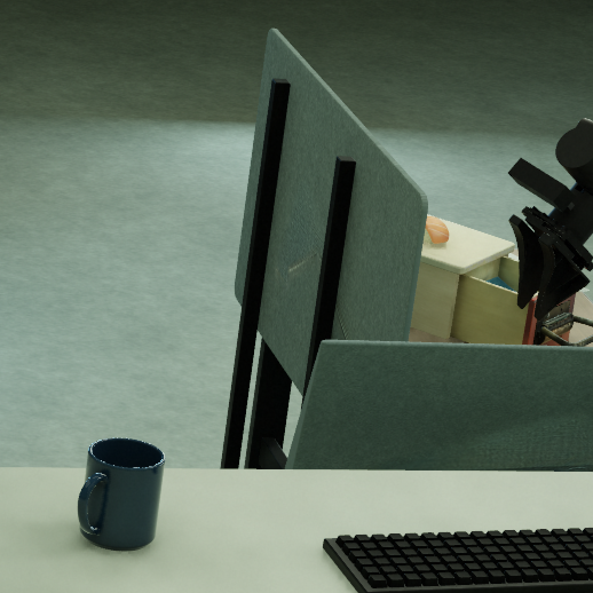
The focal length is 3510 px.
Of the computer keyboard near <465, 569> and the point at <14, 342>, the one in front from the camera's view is the computer keyboard near <465, 569>.
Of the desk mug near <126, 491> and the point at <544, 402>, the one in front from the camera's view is the desk mug near <126, 491>.
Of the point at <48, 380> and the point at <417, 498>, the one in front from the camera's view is the point at <417, 498>.
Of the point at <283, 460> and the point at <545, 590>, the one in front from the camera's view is the point at <545, 590>.
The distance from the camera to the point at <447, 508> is 3.83 meters.
